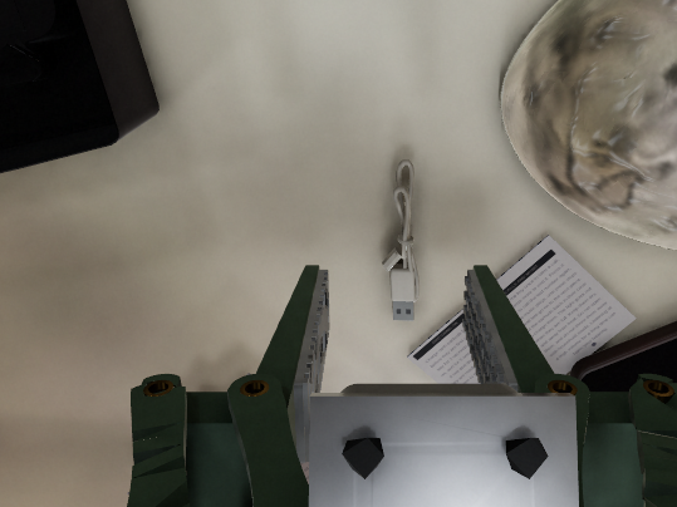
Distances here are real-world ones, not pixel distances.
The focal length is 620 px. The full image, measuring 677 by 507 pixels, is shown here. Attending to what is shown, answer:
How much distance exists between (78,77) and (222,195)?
7.1 centimetres

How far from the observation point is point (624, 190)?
22.1 cm

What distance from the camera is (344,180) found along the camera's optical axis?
0.843 ft

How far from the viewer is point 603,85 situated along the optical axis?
205 mm

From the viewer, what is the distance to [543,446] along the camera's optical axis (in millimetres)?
62

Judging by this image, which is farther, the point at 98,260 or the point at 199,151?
the point at 98,260

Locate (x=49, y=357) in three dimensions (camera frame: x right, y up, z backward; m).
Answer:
(-0.132, -0.047, -0.296)

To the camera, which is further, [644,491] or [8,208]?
[8,208]

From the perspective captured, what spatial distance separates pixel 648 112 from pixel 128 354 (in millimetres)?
241

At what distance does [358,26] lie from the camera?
0.768 ft

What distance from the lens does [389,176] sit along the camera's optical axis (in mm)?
255

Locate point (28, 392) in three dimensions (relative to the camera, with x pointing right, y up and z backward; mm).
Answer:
(-145, -65, -304)

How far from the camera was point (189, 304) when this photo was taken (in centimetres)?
28.2

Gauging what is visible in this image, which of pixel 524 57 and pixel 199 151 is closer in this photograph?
pixel 524 57

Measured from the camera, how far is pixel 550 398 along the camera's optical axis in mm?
63

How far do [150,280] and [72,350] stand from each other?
0.053 m

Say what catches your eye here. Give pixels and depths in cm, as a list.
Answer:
- white cable [401,282]: 26.4 cm

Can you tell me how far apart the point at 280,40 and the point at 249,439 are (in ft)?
0.552
